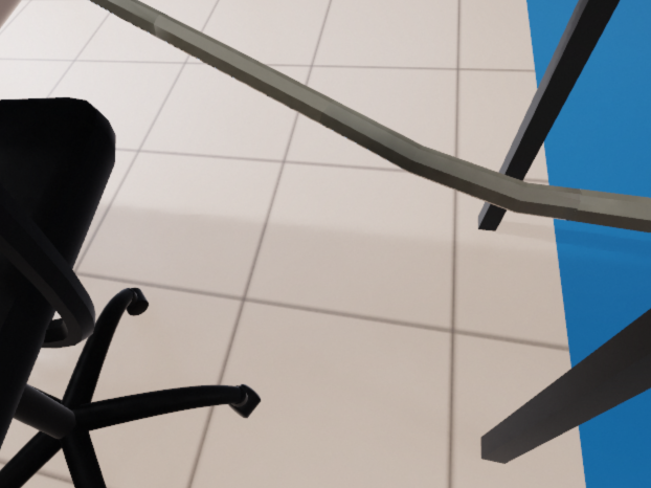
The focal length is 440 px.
depth reading for point [148, 8] (metres):
0.082
depth at point [398, 157] (metres):
0.071
measured distance point [402, 152] to point [398, 157] (metres):
0.001
lens-to-point [155, 18] distance (metres):
0.081
point-to-point distance point [240, 71]–point [155, 18] (metres):
0.021
point [402, 152] distance from lens (metres):
0.071
